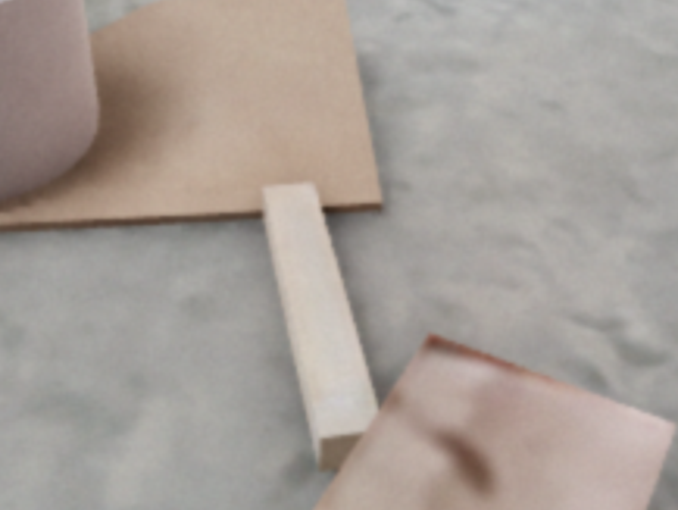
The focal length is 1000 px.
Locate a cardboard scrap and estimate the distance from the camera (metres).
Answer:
(248, 92), 0.314 metres

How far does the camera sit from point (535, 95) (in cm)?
34.4

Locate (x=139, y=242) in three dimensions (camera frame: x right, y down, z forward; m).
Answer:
(-0.054, -0.003, 0.279)

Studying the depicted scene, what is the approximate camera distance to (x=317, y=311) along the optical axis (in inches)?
9.51

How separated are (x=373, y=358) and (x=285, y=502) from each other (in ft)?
0.158

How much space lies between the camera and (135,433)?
0.745ft

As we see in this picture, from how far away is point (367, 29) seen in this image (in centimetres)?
37.5

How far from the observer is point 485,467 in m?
0.176

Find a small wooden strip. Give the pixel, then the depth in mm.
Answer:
[301, 251], 258 mm

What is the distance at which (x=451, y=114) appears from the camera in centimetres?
33.3

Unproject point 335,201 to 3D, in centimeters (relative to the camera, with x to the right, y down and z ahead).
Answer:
(-0.1, -1.4, 28.8)

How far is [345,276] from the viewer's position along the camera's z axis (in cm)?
27.0

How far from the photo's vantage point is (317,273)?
252mm
